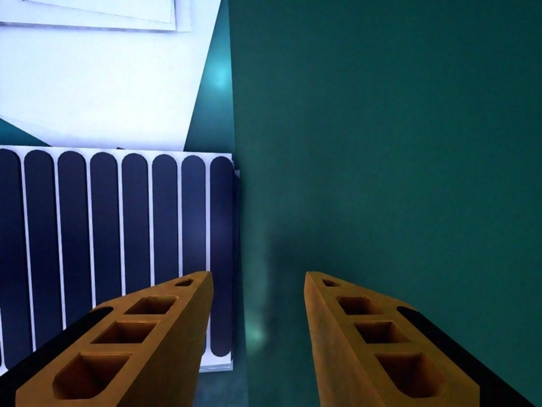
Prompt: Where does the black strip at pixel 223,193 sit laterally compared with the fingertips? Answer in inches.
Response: left 0.8 in

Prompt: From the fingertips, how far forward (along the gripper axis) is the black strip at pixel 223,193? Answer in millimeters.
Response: 44 mm

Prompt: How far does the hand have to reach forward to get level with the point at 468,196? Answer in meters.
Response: 0.064 m

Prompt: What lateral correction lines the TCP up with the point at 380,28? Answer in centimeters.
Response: right 7.5 cm

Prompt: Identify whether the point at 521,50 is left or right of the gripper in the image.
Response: right

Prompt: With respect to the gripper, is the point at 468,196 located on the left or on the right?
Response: right

